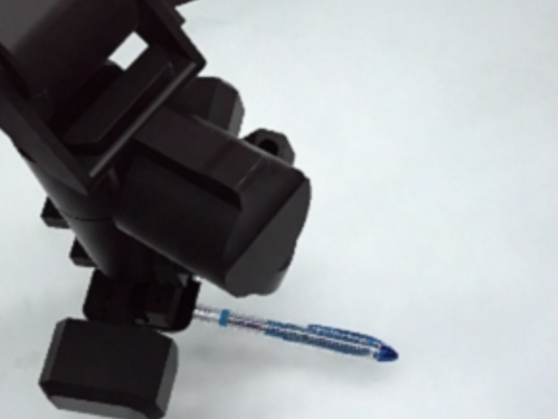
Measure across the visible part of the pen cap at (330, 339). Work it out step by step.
Real size ≈ 6.3 cm
Edge pixels: (287, 331), (397, 353)
Apparent size = √((397 - 287)² + (353 - 331)²) = 112 px
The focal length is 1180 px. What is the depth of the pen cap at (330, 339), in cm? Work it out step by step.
Depth = focal length · real size / apparent size = 1180 · 6.3 / 112 = 66.4 cm
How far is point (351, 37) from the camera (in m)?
0.78
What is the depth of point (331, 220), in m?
0.73
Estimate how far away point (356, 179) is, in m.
0.74
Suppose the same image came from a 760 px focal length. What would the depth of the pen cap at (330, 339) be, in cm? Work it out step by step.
Depth = focal length · real size / apparent size = 760 · 6.3 / 112 = 42.8 cm
